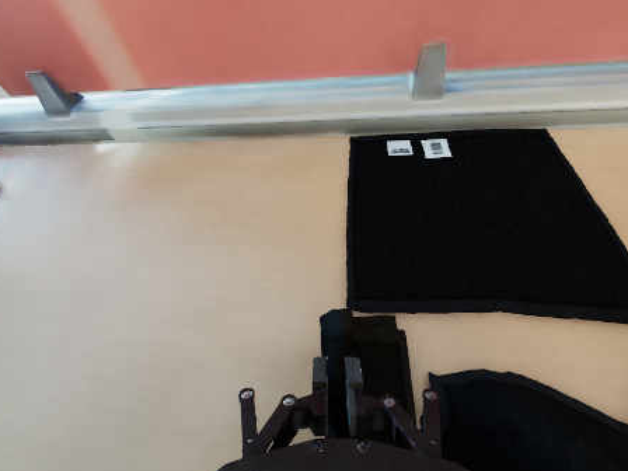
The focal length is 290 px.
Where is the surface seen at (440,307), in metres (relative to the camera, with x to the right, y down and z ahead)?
(0.134, 0.074, 0.310)

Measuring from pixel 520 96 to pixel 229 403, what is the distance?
1.875 ft

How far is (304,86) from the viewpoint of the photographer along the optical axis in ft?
1.682

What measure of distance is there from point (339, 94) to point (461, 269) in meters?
0.339

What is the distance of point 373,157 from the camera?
18.00 inches

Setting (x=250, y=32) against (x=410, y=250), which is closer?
(x=410, y=250)

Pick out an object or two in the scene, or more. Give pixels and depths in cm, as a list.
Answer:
- black cloth [417,239]: 36.2 cm

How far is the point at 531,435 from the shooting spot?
0.212 m

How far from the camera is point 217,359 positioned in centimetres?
30.8

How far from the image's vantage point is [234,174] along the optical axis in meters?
0.475

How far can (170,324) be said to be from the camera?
33.7 cm

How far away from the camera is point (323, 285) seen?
34.3cm

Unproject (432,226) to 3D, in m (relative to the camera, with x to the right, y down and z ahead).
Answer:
(0.151, -0.013, 0.370)

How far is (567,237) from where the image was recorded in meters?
0.340

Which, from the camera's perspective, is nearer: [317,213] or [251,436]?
[251,436]

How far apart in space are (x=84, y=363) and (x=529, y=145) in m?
0.644

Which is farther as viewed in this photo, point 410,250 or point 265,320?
point 410,250

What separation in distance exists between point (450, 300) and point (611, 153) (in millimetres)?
354
